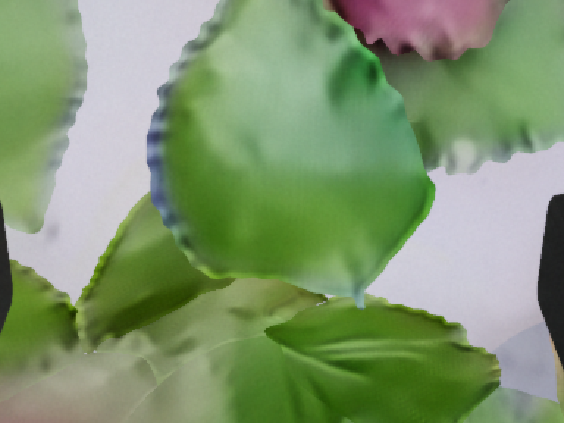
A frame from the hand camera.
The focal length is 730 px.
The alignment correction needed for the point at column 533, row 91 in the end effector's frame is 6.1 cm to the right and 0.5 cm up.
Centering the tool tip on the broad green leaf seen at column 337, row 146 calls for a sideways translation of 1.4 cm to the right.
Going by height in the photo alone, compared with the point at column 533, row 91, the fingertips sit lower.
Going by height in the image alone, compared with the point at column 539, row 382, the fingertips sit higher.
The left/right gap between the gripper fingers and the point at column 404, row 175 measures 2.8 cm to the right.
